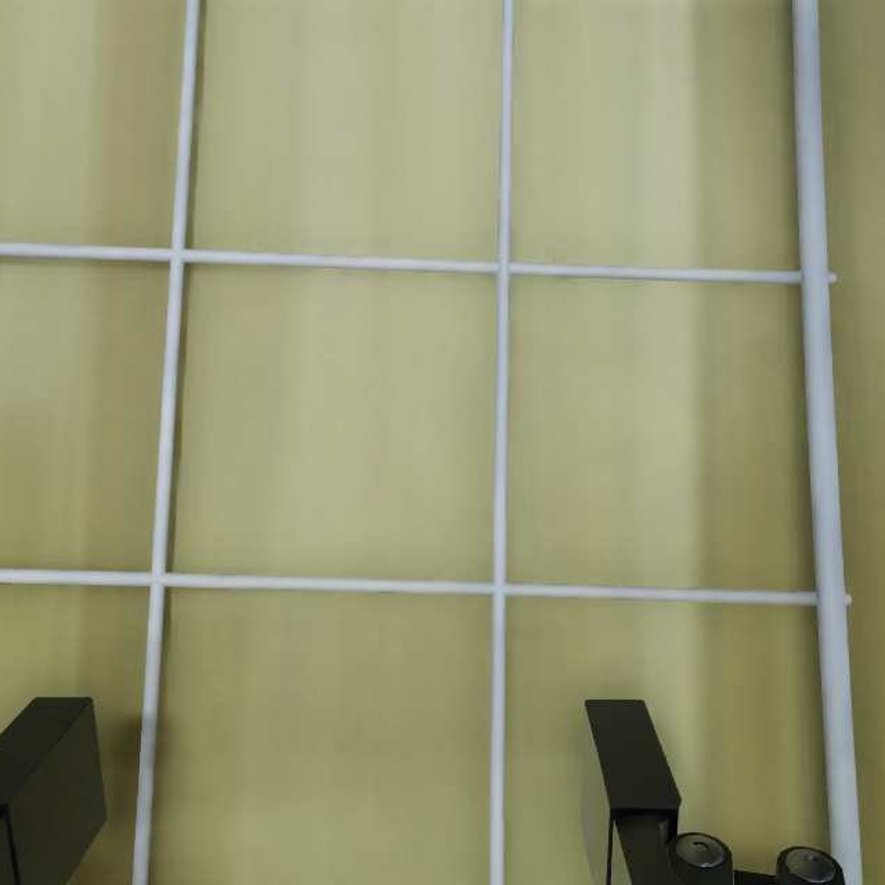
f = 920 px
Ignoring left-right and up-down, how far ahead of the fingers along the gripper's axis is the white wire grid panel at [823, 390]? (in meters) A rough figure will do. About 0.03 m.
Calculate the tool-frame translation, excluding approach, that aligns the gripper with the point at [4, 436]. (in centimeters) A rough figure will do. 5 cm left, 3 cm up.
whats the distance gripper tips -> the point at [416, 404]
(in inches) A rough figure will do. About 2 in.
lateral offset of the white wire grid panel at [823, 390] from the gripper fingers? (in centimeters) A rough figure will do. 7 cm right.
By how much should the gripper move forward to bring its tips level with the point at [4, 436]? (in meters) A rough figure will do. About 0.03 m.
